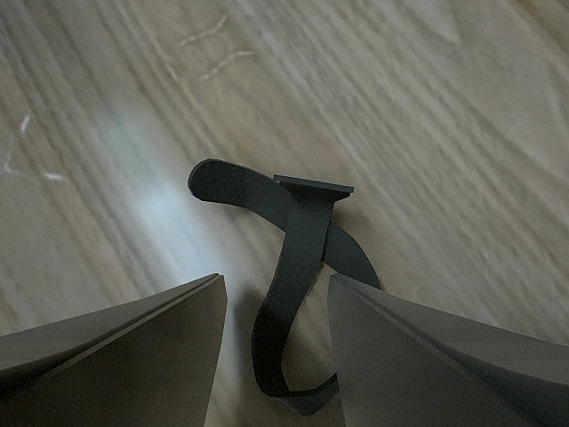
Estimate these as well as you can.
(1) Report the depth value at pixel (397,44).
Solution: Approximately 12.8 centimetres
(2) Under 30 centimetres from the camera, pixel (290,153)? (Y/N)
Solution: Y
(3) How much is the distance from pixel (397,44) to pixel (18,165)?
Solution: Approximately 13.7 centimetres
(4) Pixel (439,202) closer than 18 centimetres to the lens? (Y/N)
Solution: Y
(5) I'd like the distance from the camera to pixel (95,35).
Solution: Approximately 13.1 centimetres
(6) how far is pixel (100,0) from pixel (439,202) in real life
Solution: Approximately 14.1 centimetres
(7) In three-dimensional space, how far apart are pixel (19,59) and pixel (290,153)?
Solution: Approximately 10.4 centimetres
